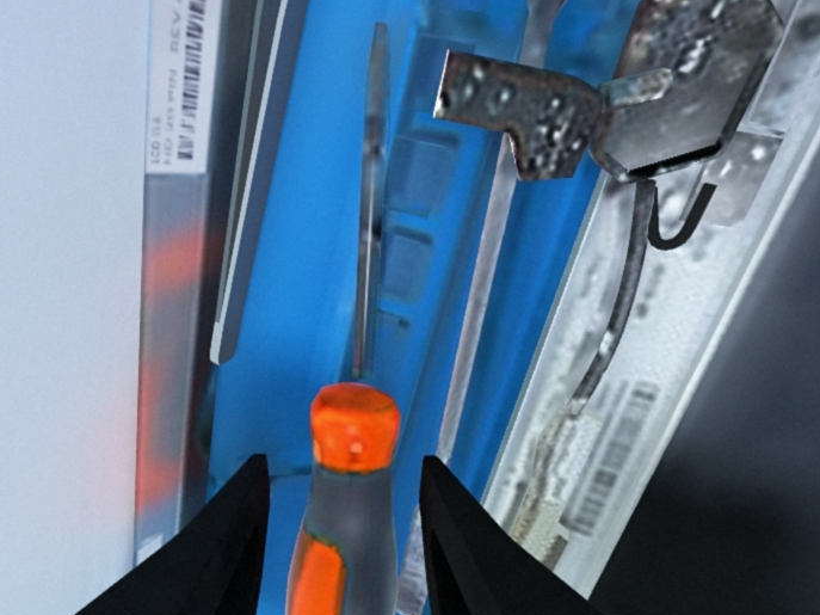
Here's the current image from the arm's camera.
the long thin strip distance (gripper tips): 3 inches
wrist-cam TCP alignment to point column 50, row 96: 2 inches left / 3 inches up
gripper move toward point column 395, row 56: 0 inches right / 3 inches up / 1 inch forward
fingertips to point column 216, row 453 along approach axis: 1 inch
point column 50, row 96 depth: 3 inches
